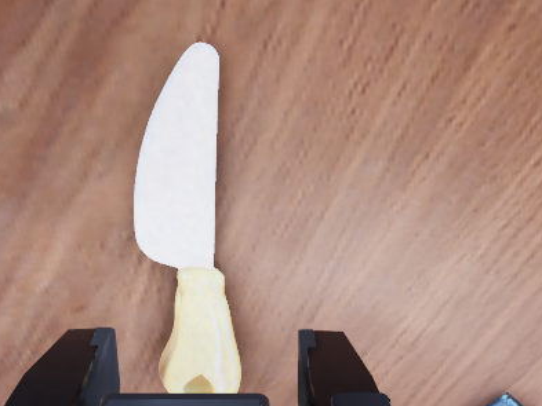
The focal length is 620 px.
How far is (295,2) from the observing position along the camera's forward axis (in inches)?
7.09

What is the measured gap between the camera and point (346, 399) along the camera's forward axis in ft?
0.430

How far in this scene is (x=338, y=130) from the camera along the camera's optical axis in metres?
0.195

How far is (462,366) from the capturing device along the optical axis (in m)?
0.230

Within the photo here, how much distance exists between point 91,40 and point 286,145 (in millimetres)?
66

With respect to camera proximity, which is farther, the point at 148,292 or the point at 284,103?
the point at 148,292

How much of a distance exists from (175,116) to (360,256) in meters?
0.078

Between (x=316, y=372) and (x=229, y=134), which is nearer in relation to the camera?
(x=316, y=372)

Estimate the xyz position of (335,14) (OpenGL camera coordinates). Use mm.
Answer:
(19, 54, -182)

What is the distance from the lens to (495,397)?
0.775 feet

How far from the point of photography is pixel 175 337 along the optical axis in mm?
208

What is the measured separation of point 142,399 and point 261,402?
19 millimetres

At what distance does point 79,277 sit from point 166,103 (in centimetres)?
6.9

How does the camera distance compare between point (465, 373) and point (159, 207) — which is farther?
point (465, 373)

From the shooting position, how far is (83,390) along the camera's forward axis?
13.5cm

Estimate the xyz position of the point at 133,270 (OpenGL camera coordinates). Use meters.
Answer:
(-0.047, -0.023, -0.208)

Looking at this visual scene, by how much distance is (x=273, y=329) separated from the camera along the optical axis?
0.722 feet
